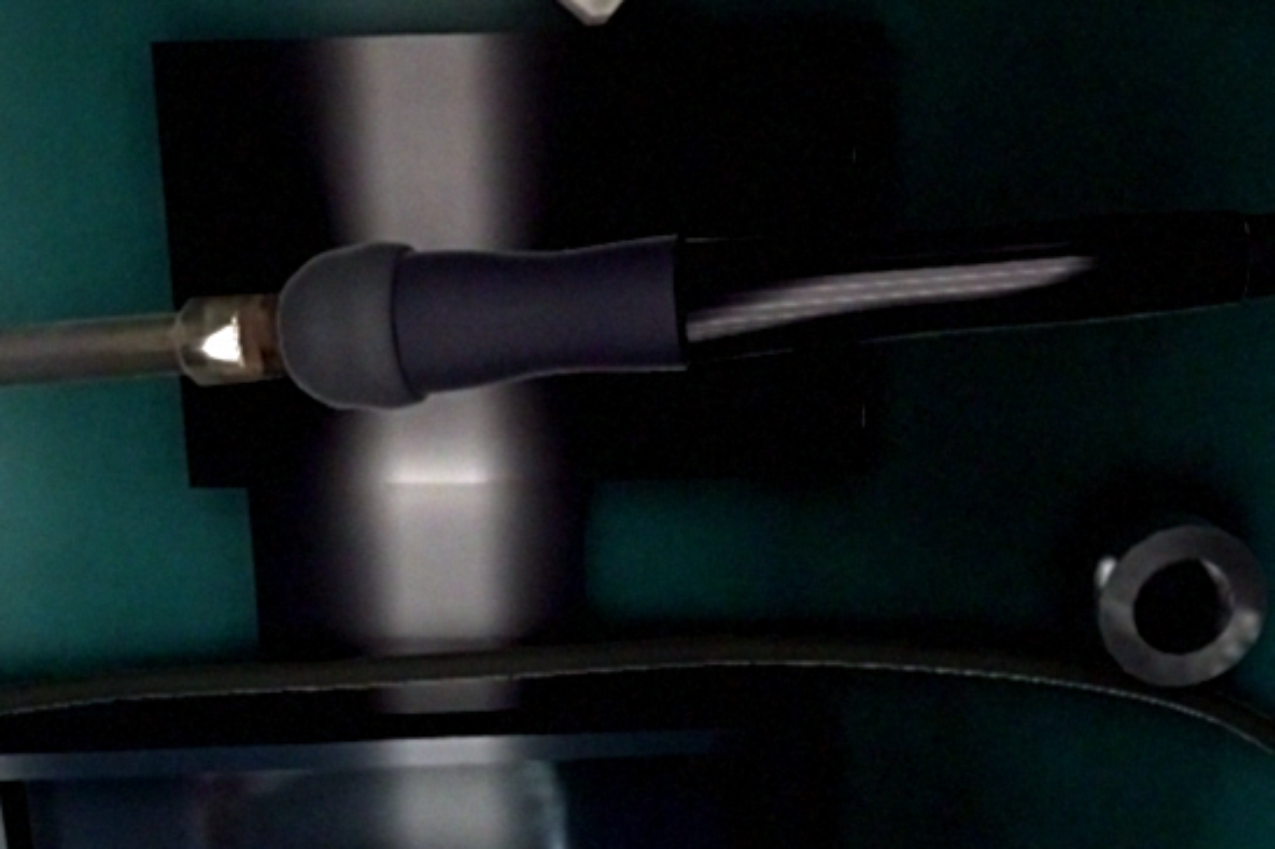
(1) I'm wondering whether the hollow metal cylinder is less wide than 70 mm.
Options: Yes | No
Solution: Yes
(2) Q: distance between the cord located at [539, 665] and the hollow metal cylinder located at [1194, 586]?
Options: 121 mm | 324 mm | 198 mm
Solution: 121 mm
